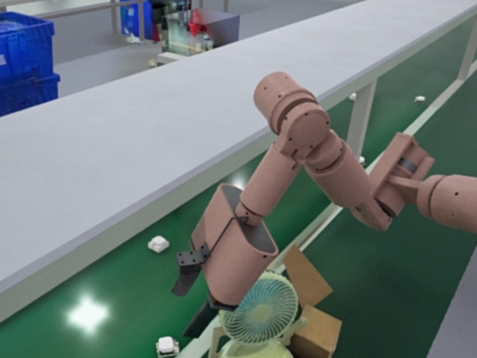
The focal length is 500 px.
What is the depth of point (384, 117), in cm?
218.3
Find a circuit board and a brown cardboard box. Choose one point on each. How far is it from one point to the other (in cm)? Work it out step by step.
Circuit board: pixel (173, 348), depth ~ 102.4 cm
Brown cardboard box: pixel (320, 325), depth ~ 99.6 cm
Gap in the image plane ~ 30.0 cm
Depth gap = 102.4 - 99.6 = 2.8 cm
Distance = sqrt(gap in the image plane**2 + depth gap**2) = sqrt(30.0**2 + 2.8**2) = 30.1 cm
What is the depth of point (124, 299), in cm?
115.3
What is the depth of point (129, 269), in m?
1.24
